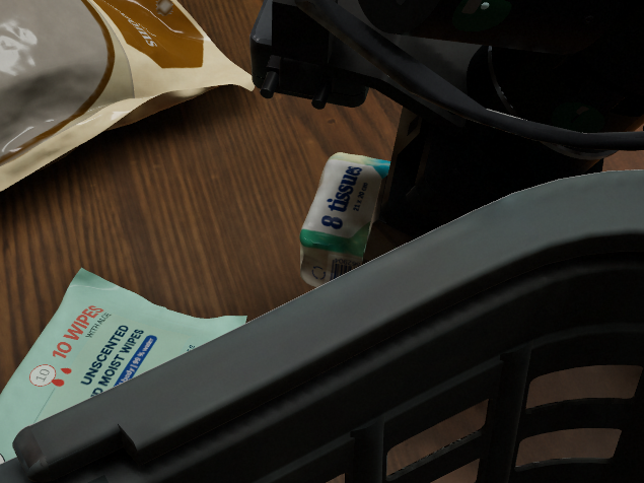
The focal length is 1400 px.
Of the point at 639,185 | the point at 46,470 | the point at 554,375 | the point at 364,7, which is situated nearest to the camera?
the point at 46,470

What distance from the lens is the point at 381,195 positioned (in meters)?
0.482

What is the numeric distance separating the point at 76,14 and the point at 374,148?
151mm

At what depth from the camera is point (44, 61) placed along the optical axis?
2.020ft

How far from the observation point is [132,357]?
22.12 inches

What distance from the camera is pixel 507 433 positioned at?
1.036 ft

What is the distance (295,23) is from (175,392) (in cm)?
22.0

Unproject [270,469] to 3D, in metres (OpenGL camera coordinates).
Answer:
(-0.010, -0.045, -0.276)

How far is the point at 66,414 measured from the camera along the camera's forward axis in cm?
25.3

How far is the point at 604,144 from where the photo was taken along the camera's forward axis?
0.336 m

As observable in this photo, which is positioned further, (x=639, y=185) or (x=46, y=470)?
(x=639, y=185)

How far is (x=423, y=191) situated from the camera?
1.504 ft

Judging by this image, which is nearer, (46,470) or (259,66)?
(46,470)

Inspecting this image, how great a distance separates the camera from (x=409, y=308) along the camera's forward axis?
0.269m

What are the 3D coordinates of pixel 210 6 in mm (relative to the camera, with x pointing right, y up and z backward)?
(-57, 120, -721)

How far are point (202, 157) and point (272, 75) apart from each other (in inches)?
7.59

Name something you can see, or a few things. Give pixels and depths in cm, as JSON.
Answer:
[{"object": "grey plastic basket", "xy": [426, 307], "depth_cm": 27.2}]

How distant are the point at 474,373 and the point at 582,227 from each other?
3.9 centimetres
